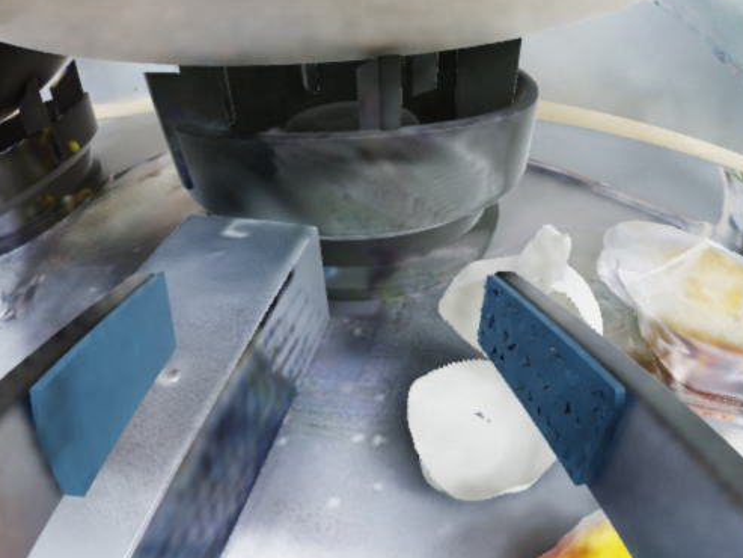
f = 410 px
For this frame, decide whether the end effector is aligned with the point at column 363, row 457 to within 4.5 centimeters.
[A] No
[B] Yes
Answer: A
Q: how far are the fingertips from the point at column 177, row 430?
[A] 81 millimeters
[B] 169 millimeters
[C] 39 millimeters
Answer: A
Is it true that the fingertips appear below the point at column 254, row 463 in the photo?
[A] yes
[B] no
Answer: B
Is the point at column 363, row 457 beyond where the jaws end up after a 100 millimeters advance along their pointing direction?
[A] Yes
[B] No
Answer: B
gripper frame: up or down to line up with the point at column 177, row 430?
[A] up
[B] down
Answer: B
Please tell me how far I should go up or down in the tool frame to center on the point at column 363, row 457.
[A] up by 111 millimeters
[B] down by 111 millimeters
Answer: B
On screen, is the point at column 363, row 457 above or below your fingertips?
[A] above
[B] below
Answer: B
